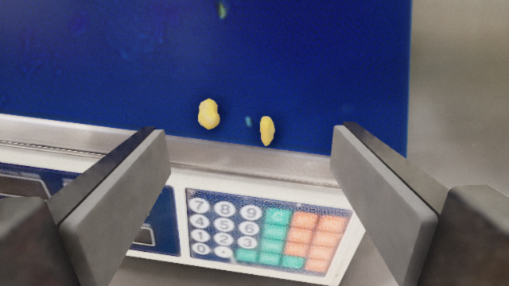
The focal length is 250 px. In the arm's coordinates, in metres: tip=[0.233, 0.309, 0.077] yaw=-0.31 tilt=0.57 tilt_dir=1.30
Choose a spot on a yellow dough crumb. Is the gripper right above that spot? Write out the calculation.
Yellow dough crumb: at (207, 120)
Where the gripper would land: (253, 161)
Offset right in the image ≈ -0.022 m
Offset up in the image ≈ 0.020 m
Image right, in the arm's axes = (cos(yaw), sin(yaw)) = (cos(-0.31), sin(-0.31)) = (0.952, -0.305)
Image up, in the arm's axes = (-sin(yaw), cos(yaw)) = (0.305, 0.952)
Move = offset right × image right + offset up × image up = -0.022 × (0.952, -0.305) + 0.020 × (0.305, 0.952) = (-0.015, 0.026) m
Goal = tip + move = (0.233, 0.309) + (-0.015, 0.026) = (0.218, 0.335) m
Length of the move = √((-0.015)² + 0.026²) = 0.030 m
Lined up (within 0.02 m)? 0.030 ≥ 0.02, so no
